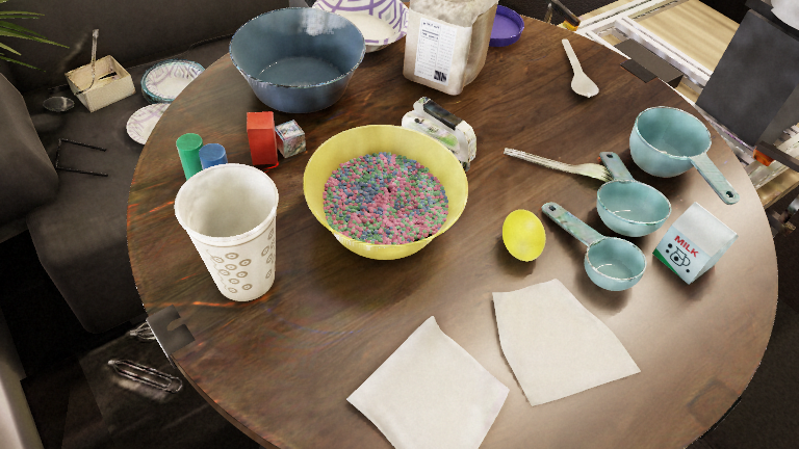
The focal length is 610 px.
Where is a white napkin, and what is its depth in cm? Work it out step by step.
Location: (429, 393)
Edges: (389, 356), (479, 446)
Apparent size = sqrt((479 - 389)^2 + (446 - 356)^2) = 127 px
True size: about 11.4 cm
Distance = focal length * true size / apparent size = 610 * 11.4 / 127 = 54.8 cm
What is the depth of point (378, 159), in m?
0.707
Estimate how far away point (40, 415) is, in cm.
158.0
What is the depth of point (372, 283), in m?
0.644
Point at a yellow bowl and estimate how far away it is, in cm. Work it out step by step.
Location: (321, 167)
Edges: (336, 135), (434, 237)
Apparent size = sqrt((434 - 336)^2 + (237 - 135)^2) = 141 px
True size: about 16.2 cm
Distance = focal length * true size / apparent size = 610 * 16.2 / 141 = 70.1 cm
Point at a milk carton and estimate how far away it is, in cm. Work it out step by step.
Location: (692, 257)
Edges: (671, 270), (716, 217)
Apparent size = sqrt((716 - 671)^2 + (270 - 217)^2) = 70 px
True size: about 7.9 cm
Distance = focal length * true size / apparent size = 610 * 7.9 / 70 = 68.8 cm
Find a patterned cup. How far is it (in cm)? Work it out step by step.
Location: (231, 219)
Edges: (206, 168), (273, 281)
Apparent size = sqrt((273 - 206)^2 + (281 - 168)^2) = 131 px
True size: about 13.5 cm
Distance = focal length * true size / apparent size = 610 * 13.5 / 131 = 62.9 cm
